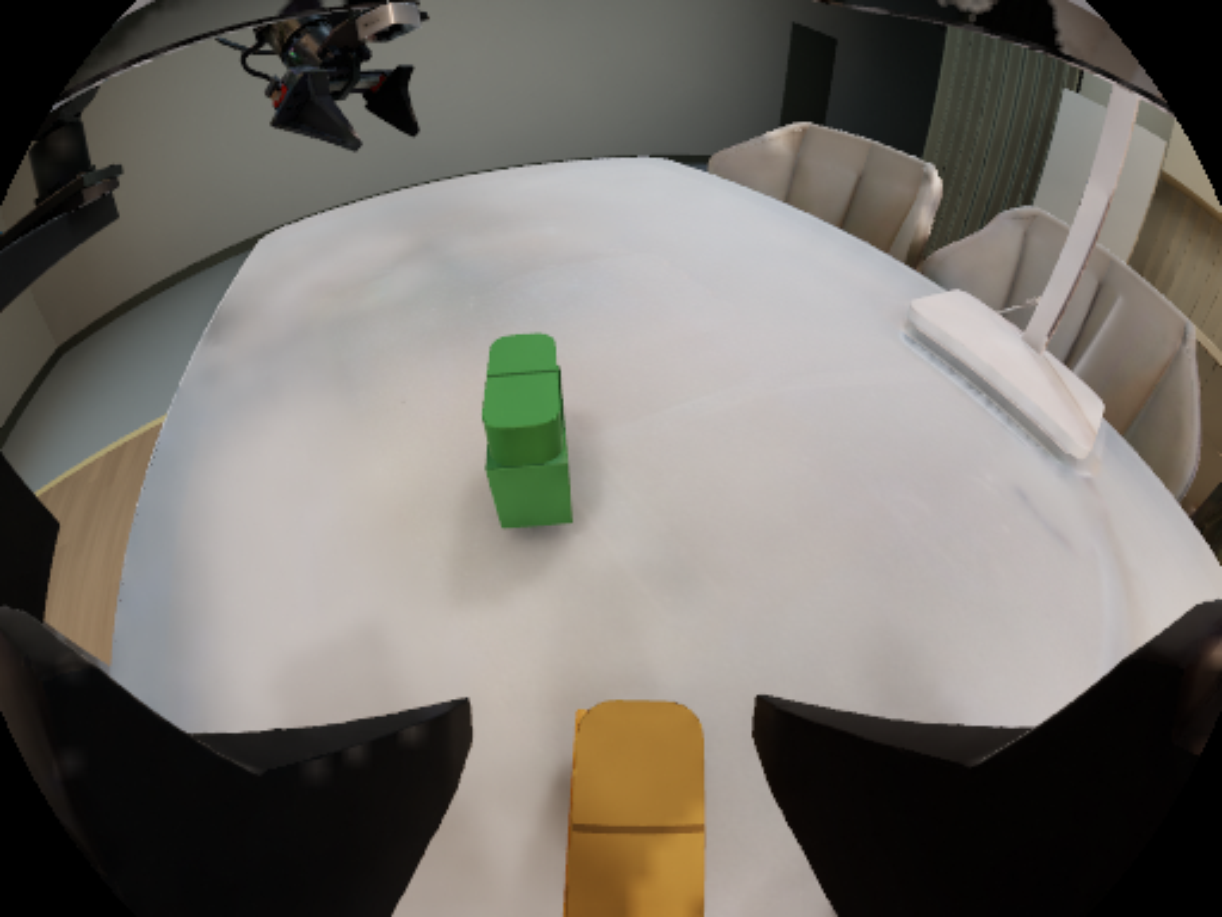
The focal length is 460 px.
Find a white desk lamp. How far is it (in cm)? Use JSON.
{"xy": [994, 335], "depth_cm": 31.3}
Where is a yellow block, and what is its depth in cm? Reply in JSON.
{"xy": [643, 808], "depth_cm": 7.4}
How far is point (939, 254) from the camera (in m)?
0.449
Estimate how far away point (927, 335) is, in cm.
33.1
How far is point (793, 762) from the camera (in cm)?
5.9
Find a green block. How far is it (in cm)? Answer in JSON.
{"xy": [533, 500], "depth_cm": 17.7}
